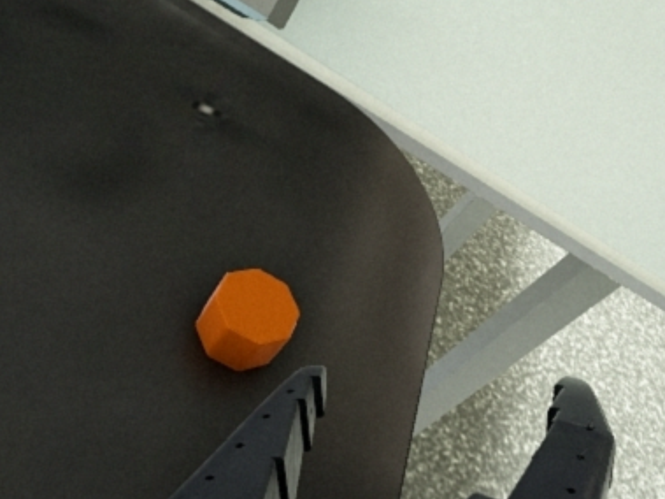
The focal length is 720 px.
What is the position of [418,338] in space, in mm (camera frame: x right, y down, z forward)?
(37, 38, 306)

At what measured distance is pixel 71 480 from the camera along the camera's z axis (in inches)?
8.38

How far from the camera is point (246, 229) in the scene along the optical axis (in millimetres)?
296

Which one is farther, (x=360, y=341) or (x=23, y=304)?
(x=360, y=341)

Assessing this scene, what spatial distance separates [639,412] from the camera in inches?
58.92

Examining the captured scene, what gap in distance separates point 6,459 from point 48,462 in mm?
11

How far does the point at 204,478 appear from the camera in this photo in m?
0.13

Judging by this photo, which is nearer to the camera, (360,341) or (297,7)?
(360,341)

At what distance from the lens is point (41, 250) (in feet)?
0.82

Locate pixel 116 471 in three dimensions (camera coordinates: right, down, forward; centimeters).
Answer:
(-6.4, 6.6, 22.0)

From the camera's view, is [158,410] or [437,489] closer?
[158,410]

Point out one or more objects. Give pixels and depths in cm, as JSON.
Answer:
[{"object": "orange octagonal token", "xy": [232, 322], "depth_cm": 24.2}]

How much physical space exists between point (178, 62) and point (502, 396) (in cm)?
113.7

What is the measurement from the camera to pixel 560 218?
0.41 metres

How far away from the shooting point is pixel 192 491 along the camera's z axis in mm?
127

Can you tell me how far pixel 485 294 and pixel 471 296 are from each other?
0.04 metres

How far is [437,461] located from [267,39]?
3.124ft

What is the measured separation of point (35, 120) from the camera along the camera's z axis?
11.01 inches
